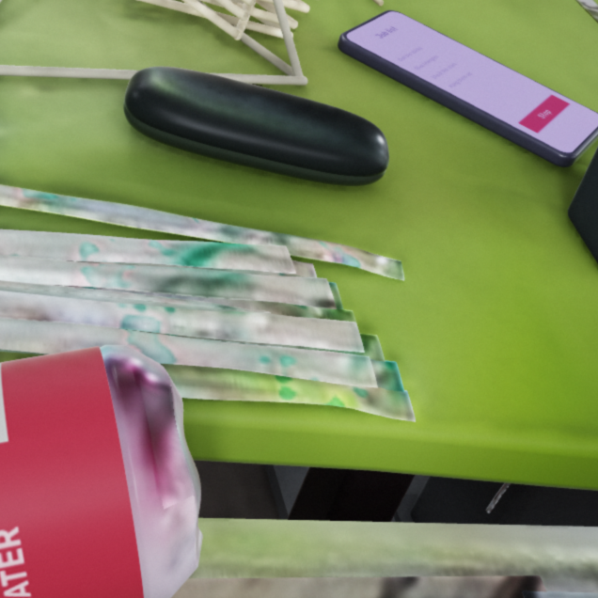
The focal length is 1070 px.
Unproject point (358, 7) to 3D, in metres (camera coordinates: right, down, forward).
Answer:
(0.039, -0.190, 0.698)

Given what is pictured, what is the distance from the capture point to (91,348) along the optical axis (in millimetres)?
314

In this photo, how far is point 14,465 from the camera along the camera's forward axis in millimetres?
277

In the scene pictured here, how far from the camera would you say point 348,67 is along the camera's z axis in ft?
2.058

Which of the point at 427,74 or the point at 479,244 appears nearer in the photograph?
the point at 479,244

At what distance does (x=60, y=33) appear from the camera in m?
0.564

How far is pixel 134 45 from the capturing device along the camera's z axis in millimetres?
576

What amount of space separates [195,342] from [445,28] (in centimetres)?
39.2

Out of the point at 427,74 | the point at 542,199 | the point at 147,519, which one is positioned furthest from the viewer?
the point at 427,74

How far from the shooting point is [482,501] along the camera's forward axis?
48.18 inches

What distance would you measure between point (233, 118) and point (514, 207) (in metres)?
0.160

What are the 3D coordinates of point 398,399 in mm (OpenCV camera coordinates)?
(39, 39, 417)

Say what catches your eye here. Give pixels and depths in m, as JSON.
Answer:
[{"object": "black glasses case", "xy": [150, 100], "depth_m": 0.489}, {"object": "smartphone", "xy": [464, 91], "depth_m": 0.620}, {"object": "flat whitish strips", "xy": [118, 312], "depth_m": 0.399}]

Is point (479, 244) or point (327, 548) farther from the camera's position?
point (479, 244)

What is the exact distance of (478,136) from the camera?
0.606 meters

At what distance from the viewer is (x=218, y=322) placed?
41.0 cm

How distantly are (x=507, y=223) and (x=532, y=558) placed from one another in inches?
7.44

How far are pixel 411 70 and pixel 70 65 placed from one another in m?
0.199
